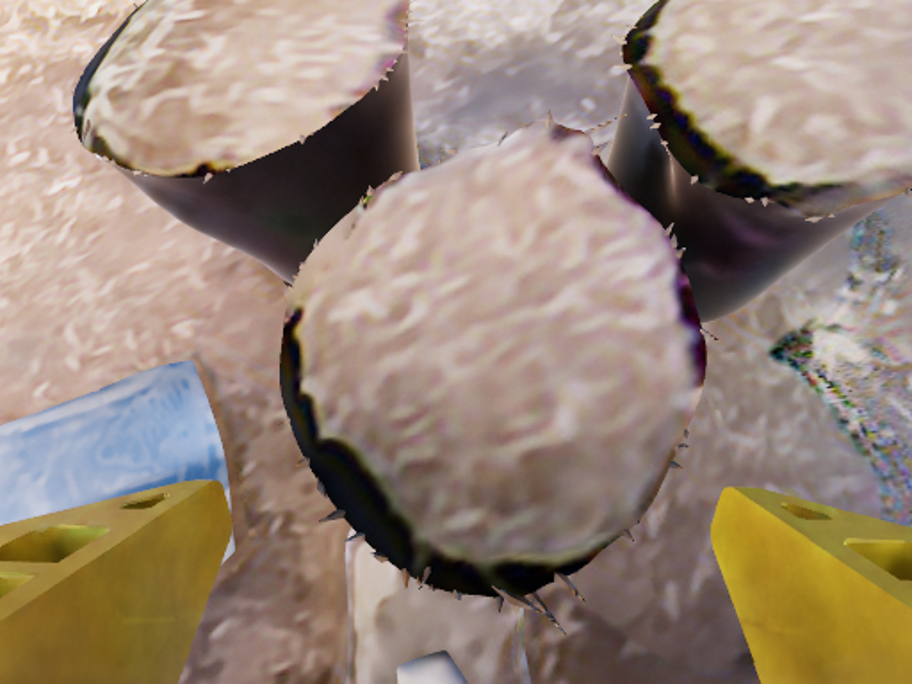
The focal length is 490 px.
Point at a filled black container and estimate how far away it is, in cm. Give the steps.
Location: (467, 373)
Endpoints: (408, 172), (582, 567)
Size in pixels = √((582 - 408)² + (567 - 172)²) = 432 px
Physical size ≈ 10.0 cm
Depth = focal length · physical size / size in pixels = 490 · 10.0 / 432 = 11.3 cm
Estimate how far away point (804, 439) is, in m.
0.210
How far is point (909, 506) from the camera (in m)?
0.202
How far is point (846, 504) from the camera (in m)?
0.202
